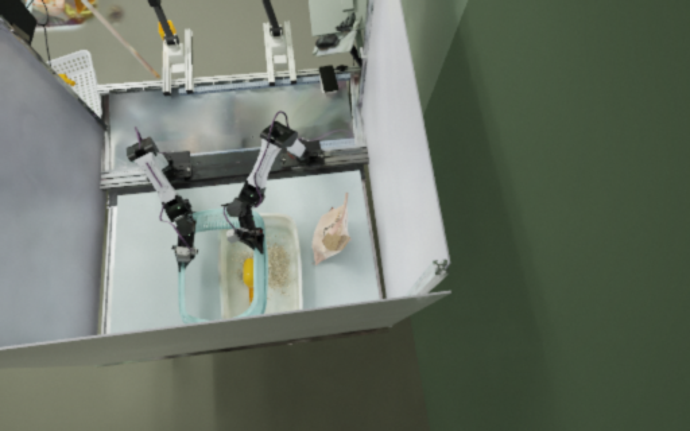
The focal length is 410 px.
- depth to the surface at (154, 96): 202cm
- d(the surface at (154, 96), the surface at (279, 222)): 93cm
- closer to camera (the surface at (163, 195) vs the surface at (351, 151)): the surface at (163, 195)
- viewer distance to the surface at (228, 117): 199cm
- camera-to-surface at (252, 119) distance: 199cm
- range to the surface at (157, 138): 194cm
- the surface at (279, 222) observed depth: 178cm
